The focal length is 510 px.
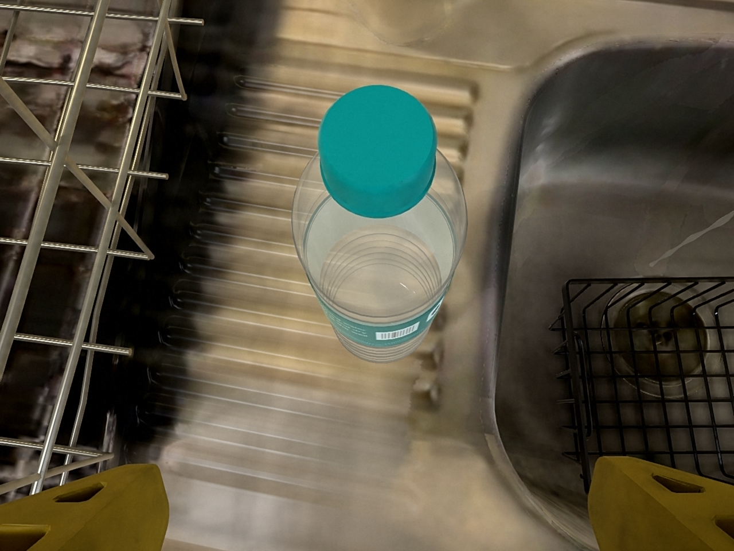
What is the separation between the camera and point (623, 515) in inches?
3.24

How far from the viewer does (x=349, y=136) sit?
0.404ft

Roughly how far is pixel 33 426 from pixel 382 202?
0.894 ft

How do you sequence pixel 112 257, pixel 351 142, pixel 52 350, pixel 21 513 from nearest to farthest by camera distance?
pixel 21 513 < pixel 351 142 < pixel 112 257 < pixel 52 350

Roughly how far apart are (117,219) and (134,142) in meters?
0.031

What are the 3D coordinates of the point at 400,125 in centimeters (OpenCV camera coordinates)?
(0.8, -3.6, 12.4)

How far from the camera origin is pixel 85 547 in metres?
0.070

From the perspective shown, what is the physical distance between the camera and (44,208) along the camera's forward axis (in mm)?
138

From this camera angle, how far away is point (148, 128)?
0.337 m

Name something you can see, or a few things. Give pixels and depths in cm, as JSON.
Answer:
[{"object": "black wire basket", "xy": [579, 404], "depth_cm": 38.8}]

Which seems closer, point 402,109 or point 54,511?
point 54,511

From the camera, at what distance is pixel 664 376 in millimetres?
476

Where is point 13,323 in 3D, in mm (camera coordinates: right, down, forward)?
(-90, 12, 131)

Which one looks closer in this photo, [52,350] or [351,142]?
[351,142]

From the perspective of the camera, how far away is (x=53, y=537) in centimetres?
6.7

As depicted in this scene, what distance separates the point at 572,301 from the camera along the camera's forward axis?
463mm

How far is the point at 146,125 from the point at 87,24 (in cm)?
14.2

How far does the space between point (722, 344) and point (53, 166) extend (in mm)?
549
